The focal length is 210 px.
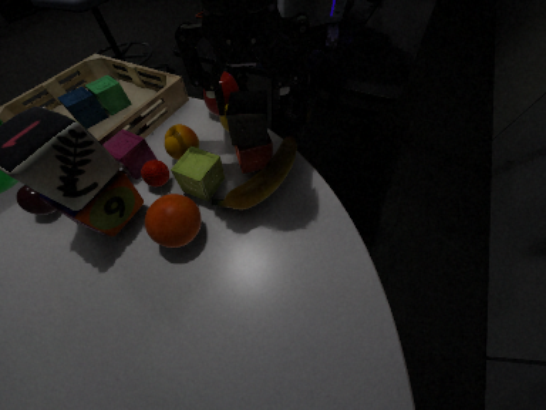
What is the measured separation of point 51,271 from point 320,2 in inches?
28.87

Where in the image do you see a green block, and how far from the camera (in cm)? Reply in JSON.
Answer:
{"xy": [198, 165], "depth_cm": 30.2}

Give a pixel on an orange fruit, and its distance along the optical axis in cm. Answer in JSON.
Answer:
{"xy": [174, 222], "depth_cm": 24.0}

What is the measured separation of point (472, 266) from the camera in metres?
1.053

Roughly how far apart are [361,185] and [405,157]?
1.197ft

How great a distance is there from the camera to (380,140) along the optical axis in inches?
58.00

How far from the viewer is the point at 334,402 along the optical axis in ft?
0.705

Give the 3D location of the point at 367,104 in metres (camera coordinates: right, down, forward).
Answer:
(0.672, -0.738, 1.672)

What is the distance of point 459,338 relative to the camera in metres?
0.905

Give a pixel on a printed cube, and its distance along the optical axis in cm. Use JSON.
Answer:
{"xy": [16, 147], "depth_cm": 17.0}

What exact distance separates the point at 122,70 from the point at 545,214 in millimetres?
1476

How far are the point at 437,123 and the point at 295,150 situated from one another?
1.648m

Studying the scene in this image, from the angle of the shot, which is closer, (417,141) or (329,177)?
(329,177)

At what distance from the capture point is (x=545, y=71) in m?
1.287

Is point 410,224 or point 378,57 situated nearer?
point 378,57

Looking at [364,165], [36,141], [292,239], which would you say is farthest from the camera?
[364,165]

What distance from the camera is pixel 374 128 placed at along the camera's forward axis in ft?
5.024

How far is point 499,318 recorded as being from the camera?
2.918ft

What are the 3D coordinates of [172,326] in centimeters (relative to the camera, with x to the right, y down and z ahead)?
(-12.1, 14.4, 23.9)

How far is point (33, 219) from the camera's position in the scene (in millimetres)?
304
